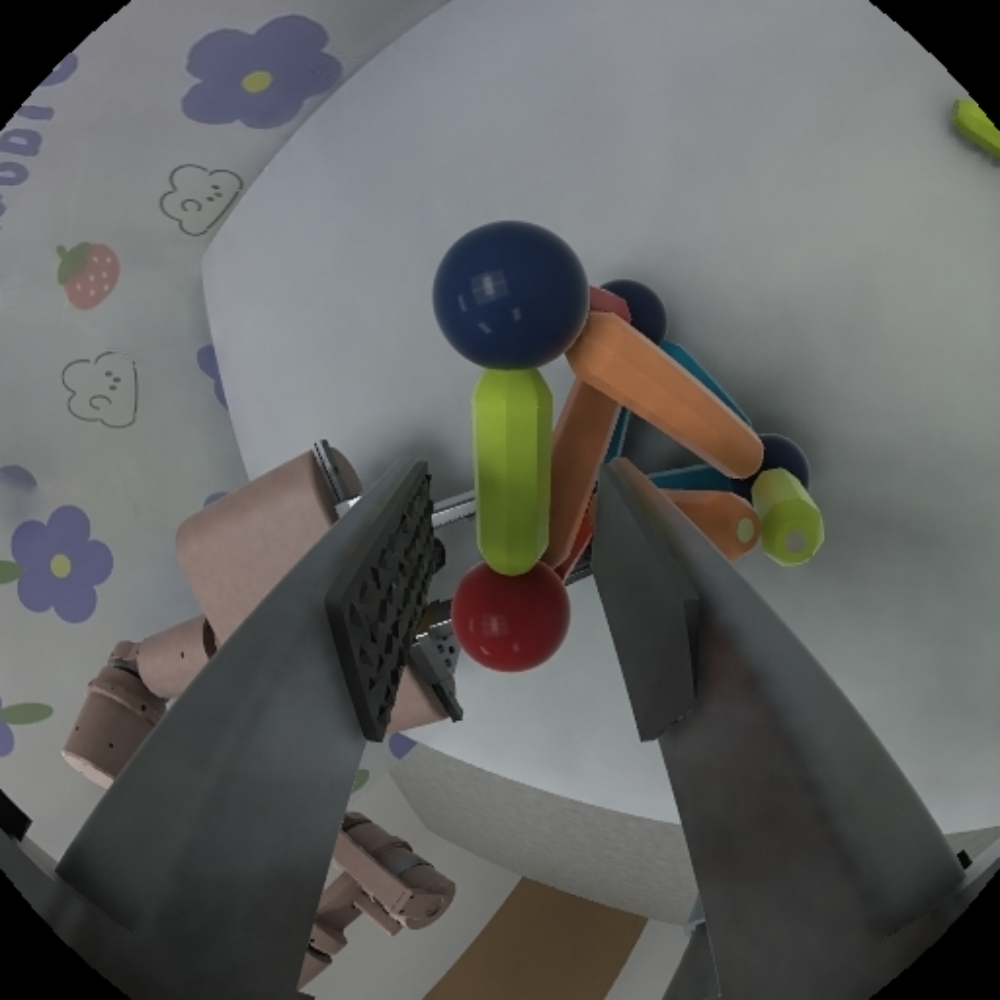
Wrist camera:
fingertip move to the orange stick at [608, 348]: Right: 2.1 cm, then up: 3.5 cm, then forward: 1.3 cm.
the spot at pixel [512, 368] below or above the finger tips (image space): Above.
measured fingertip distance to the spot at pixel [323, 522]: 10.7 cm.
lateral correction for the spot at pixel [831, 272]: Right.
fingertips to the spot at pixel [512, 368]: Left: 0.0 cm, then up: 3.0 cm, then forward: 0.6 cm.
